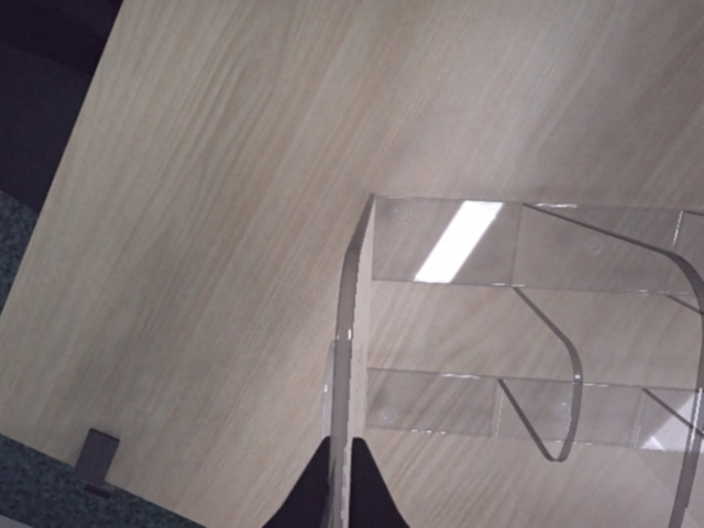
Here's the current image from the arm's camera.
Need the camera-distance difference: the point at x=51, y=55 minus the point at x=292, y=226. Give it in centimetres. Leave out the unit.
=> 24.2
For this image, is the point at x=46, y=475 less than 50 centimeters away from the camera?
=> no
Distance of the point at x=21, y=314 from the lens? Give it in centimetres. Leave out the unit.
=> 24.6
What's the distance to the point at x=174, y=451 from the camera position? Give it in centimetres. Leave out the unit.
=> 26.7
